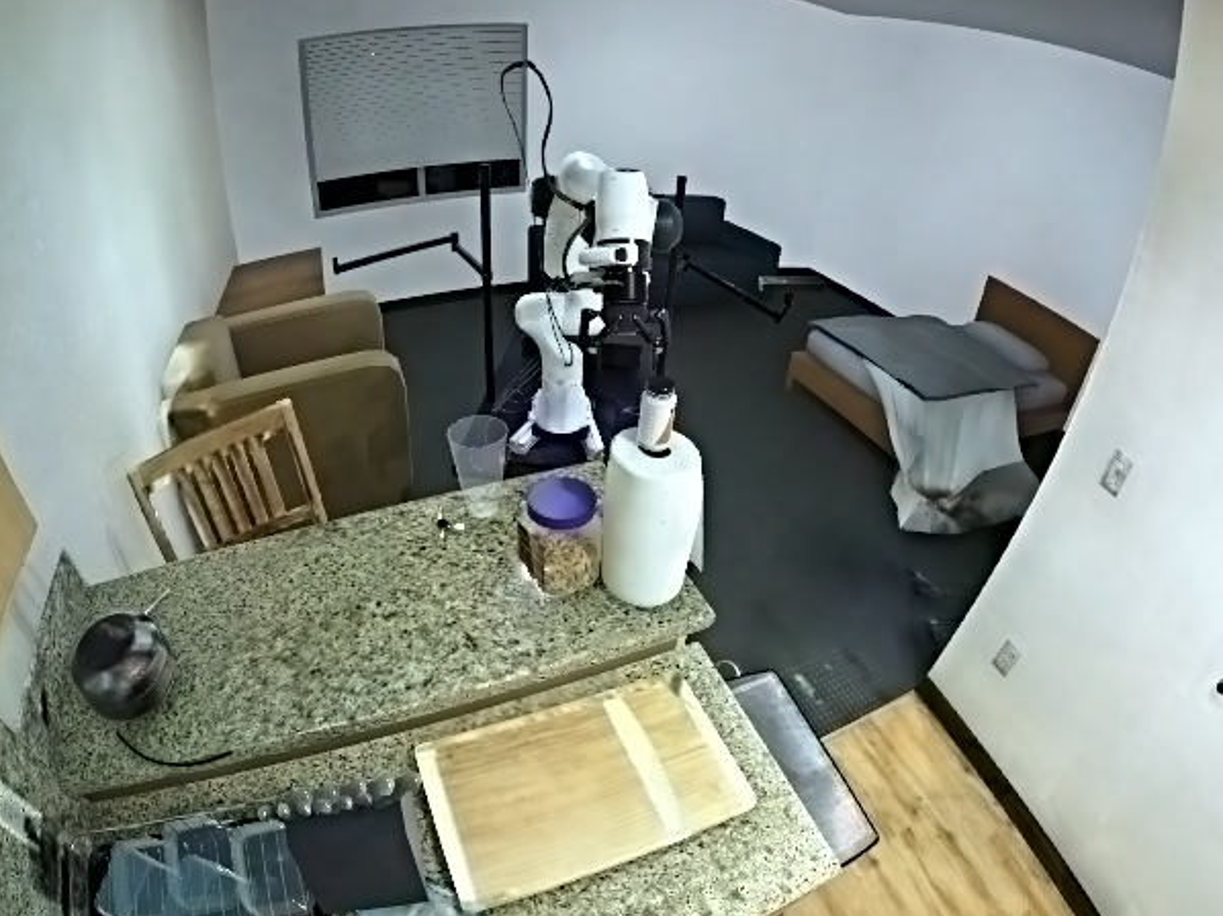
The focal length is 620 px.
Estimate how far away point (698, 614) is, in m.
1.055
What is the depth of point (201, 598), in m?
1.043
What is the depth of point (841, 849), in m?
1.030
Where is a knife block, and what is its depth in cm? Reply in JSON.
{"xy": [338, 863], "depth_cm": 70.0}
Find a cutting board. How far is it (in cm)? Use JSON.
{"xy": [569, 765], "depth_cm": 93.7}
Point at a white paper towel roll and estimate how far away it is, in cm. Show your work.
Location: (643, 495)
Endpoints: (603, 515), (703, 519)
Apparent size = √((703 − 603)² + (519 − 515)²) = 100 px
Physical size ≈ 15.9 cm
Distance = focal length × physical size ÷ apparent size = 620 × 15.9 ÷ 100 = 98.6 cm
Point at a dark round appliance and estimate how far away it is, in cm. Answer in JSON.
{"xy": [111, 649], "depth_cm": 79.4}
